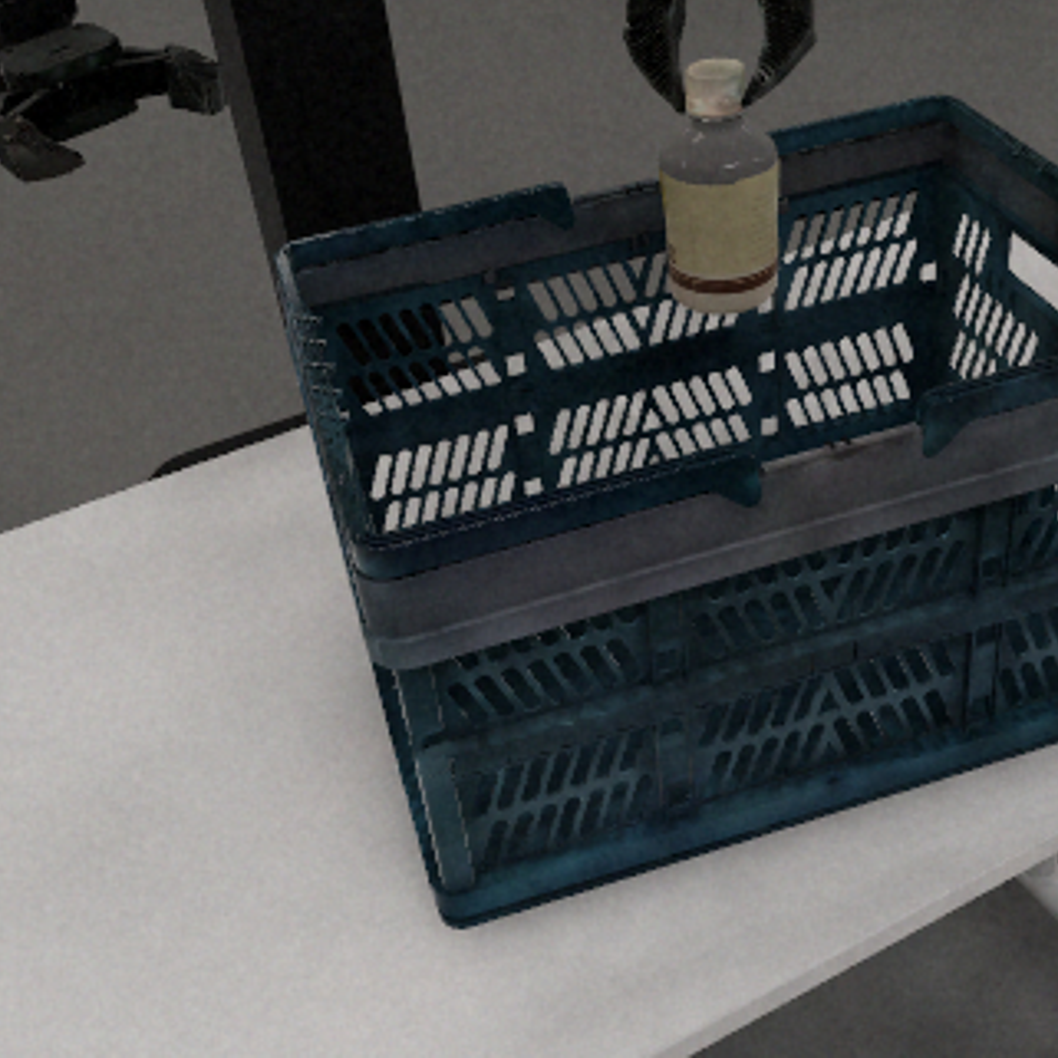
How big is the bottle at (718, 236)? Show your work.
Real span: about 10.7 cm
Opposite edges: (718, 116), (718, 316)
Span in the image = 316 - 116 = 200 px
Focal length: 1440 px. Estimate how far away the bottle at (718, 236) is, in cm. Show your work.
Depth = focal length * real span / span in the image = 1440 * 10.7 / 200 = 77.0 cm
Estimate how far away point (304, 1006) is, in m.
0.707
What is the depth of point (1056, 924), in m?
1.575
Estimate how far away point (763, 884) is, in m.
0.737
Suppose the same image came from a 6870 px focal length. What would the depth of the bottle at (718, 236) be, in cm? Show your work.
Depth = focal length * real span / span in the image = 6870 * 10.7 / 200 = 367.5 cm
